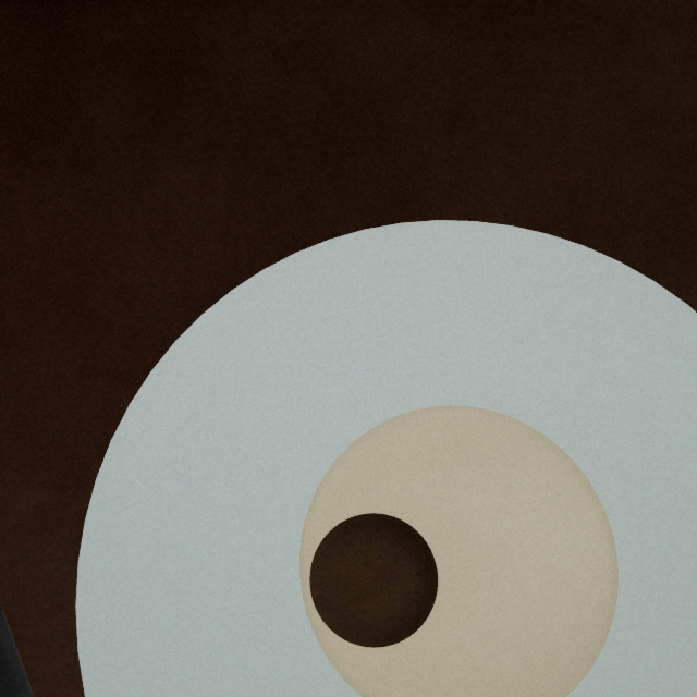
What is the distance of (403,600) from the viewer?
0.24 meters

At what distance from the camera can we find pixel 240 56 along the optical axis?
305 millimetres

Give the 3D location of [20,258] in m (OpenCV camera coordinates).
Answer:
(-0.122, -0.033, 0.280)

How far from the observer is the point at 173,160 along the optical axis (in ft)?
0.96

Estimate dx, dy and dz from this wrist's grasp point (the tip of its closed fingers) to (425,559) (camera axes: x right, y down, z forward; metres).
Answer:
(0.018, 0.041, 0.116)

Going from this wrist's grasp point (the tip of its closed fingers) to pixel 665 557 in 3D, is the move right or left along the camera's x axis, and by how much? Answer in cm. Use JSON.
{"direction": "right", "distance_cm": 3.3}

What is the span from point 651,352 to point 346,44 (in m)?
0.24

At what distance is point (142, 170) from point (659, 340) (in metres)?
0.23

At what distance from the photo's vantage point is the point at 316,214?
28.2 centimetres

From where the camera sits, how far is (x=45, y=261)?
0.28m

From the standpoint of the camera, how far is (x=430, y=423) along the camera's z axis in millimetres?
109

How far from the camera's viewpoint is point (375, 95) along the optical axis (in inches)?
11.71

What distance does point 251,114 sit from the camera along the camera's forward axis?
296 millimetres

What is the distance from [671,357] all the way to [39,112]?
27.5cm

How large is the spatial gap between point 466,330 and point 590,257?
2.1cm

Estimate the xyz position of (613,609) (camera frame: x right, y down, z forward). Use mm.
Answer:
(33, 32, 93)

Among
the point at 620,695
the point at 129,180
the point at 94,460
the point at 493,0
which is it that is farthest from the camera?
the point at 493,0

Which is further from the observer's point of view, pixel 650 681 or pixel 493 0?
pixel 493 0

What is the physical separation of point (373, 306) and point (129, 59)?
9.71 inches

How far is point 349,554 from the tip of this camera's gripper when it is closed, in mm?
124

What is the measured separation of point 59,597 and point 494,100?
23.7cm

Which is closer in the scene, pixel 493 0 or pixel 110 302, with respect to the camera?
pixel 110 302

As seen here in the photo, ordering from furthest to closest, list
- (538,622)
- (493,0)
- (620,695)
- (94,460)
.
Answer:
(493,0)
(94,460)
(538,622)
(620,695)

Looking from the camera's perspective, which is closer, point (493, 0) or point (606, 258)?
point (606, 258)

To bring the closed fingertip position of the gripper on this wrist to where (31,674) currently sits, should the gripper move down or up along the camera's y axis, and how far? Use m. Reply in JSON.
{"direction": "down", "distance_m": 0.075}

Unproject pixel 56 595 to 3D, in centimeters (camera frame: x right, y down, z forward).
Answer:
(-9.4, 7.9, 24.3)

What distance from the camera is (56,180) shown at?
29.0 centimetres
